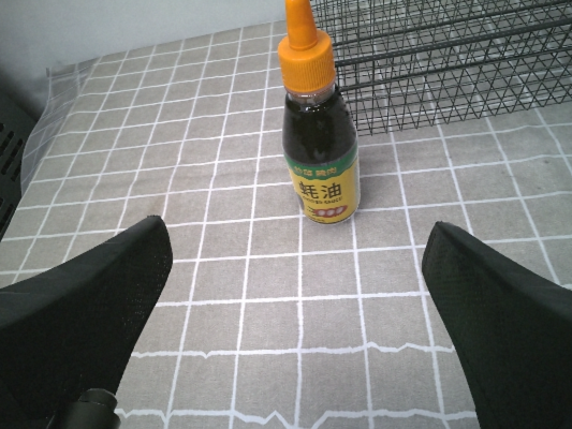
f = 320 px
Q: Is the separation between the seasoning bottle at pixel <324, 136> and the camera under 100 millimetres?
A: no
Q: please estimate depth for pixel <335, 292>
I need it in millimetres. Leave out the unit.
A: 256
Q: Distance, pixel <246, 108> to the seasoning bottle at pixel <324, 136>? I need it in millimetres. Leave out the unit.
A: 225
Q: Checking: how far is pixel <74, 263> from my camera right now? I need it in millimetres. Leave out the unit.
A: 84
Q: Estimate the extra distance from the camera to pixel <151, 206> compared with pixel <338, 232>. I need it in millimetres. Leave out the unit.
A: 61
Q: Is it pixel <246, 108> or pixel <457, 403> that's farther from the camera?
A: pixel <246, 108>
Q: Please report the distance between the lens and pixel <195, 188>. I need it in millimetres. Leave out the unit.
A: 344
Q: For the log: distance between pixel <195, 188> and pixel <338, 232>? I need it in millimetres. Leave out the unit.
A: 159
